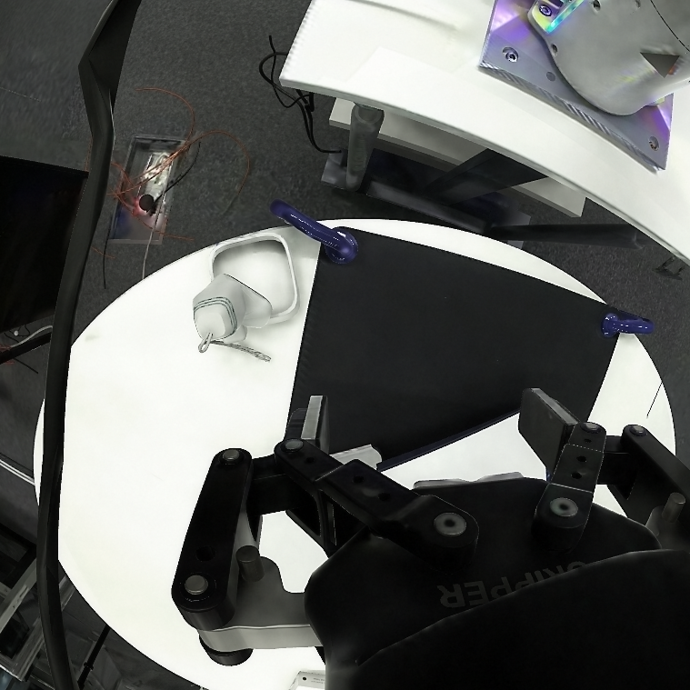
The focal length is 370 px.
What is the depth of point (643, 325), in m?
0.357
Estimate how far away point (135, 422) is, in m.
0.402
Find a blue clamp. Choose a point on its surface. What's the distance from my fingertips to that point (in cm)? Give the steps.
Where the fingertips would meet: at (424, 400), depth ≈ 16.8 cm
Blue clamp: at (342, 239), depth ≈ 32.4 cm
Forward = object depth − fingertip depth = 32.4 − 16.8 = 15.6 cm
Right of the fingertips ≈ -4.4 cm
Down from the fingertips ≈ -12.1 cm
Distance = √(forward² + right² + down²) = √(15.6² + (-4.4)² + (-12.1)²) = 20.2 cm
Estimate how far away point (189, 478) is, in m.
0.426
